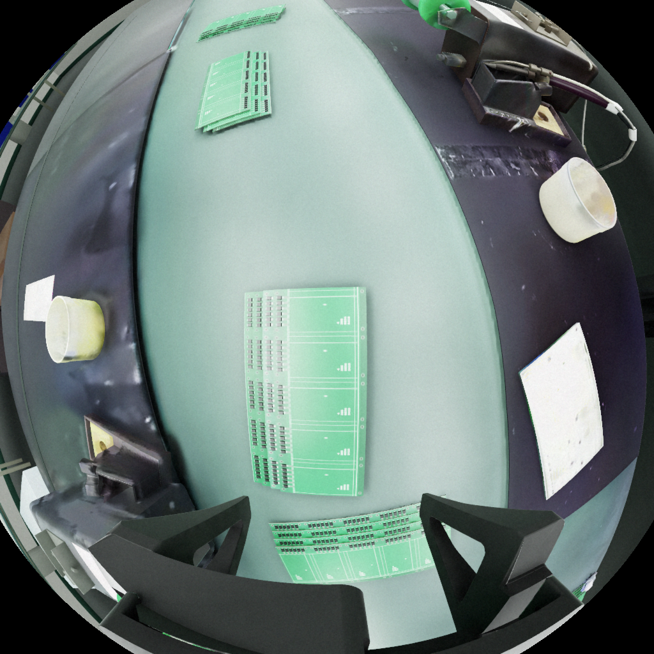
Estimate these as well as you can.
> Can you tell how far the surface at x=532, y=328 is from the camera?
204 mm
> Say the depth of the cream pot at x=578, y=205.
148 mm
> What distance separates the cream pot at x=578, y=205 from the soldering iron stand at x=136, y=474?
521 mm
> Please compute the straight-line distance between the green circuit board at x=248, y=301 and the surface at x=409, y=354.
156 mm
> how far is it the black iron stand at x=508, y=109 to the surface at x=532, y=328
268 mm
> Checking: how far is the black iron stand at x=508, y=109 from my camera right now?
184 mm
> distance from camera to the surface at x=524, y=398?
203 mm
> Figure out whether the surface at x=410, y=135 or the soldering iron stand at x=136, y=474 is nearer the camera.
the soldering iron stand at x=136, y=474
